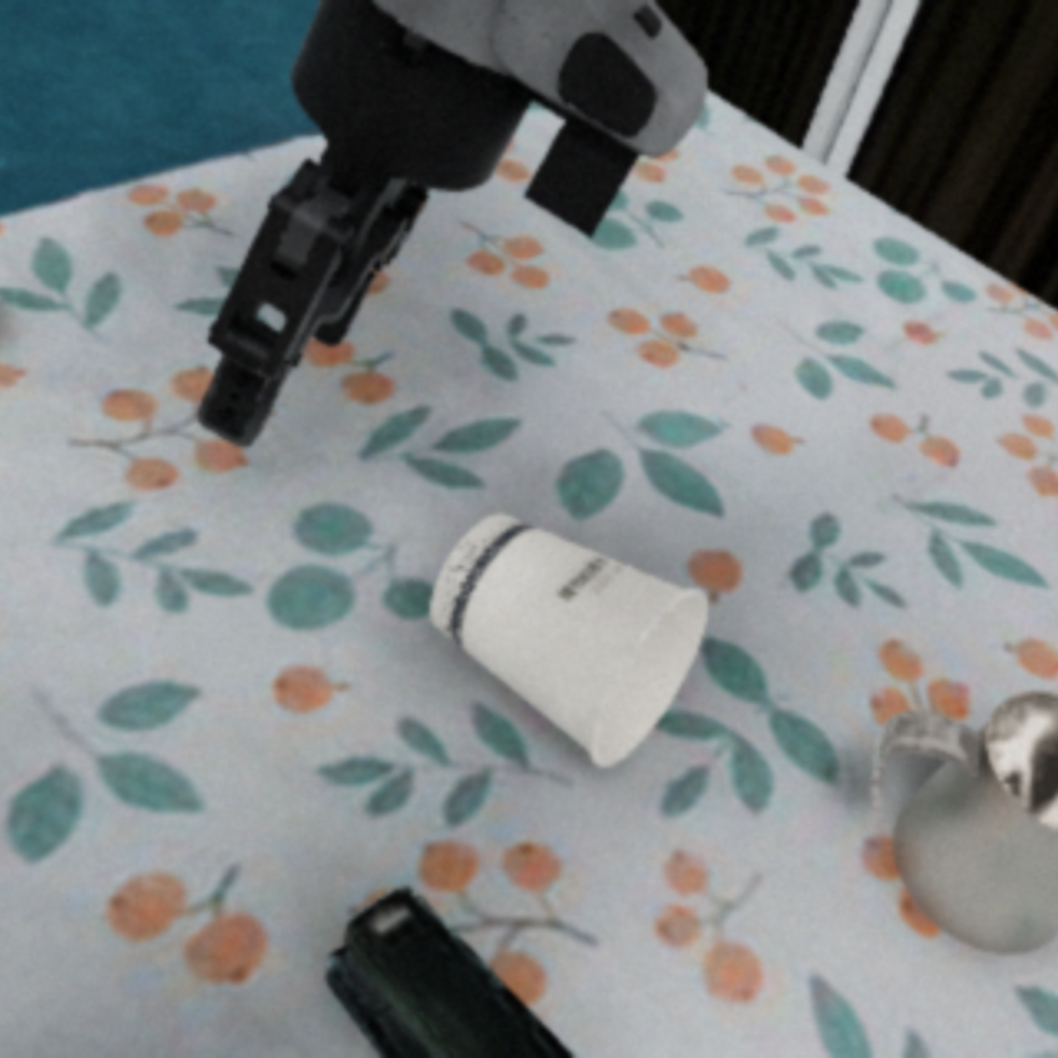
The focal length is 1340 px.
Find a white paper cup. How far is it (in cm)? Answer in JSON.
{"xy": [567, 659], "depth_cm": 48.2}
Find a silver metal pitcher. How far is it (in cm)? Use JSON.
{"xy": [1000, 897], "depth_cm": 48.5}
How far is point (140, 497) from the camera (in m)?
0.549
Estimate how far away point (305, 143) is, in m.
0.759
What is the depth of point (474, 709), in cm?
52.0
